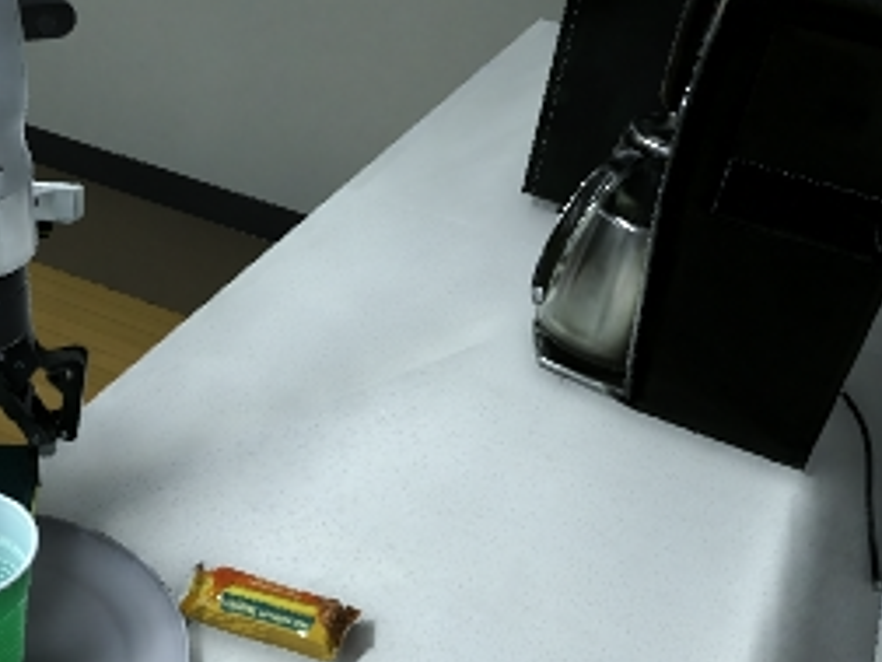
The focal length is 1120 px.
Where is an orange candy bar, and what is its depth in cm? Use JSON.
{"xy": [260, 618], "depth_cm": 73.9}
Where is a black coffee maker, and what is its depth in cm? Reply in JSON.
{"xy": [841, 96], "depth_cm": 78.4}
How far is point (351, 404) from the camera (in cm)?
96.7
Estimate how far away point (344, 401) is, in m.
0.970
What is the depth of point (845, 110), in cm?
78.8
